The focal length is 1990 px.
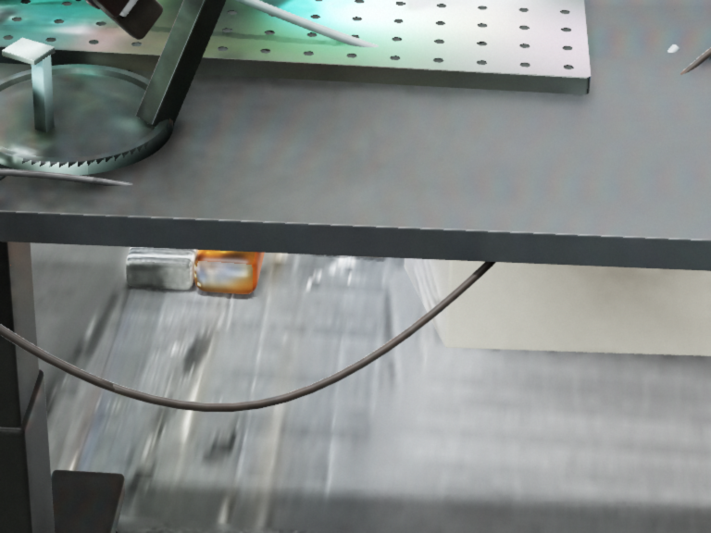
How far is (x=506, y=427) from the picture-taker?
2110 millimetres

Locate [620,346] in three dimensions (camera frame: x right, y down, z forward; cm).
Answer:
(29.6, 8.9, 222.4)

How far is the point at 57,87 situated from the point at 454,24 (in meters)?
0.245

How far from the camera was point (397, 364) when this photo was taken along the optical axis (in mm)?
2202

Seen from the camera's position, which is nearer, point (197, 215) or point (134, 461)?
point (197, 215)

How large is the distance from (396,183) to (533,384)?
1137 millimetres

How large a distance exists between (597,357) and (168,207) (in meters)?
1.247

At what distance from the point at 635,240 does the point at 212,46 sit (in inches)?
11.63

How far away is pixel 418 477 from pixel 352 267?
39.8cm

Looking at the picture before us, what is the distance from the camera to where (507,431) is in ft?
6.901

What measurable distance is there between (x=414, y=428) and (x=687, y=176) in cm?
105.2

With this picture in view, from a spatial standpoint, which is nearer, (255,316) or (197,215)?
(197,215)

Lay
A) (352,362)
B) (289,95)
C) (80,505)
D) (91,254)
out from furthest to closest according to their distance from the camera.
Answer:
(91,254) > (352,362) > (80,505) > (289,95)

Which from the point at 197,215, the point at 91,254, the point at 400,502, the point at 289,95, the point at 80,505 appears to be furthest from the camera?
the point at 91,254

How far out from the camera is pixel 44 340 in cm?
222.4

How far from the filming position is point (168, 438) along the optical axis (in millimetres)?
2080

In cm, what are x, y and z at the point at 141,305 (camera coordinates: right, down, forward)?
(-24.6, 4.5, 228.6)

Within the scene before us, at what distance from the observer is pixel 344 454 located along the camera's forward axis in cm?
206.4

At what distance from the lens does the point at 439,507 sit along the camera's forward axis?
1.996 metres

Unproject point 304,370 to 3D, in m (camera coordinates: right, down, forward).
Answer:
(-0.056, 0.114, 2.187)

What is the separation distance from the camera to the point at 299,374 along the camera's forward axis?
7.156ft

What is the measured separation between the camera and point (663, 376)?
7.201ft
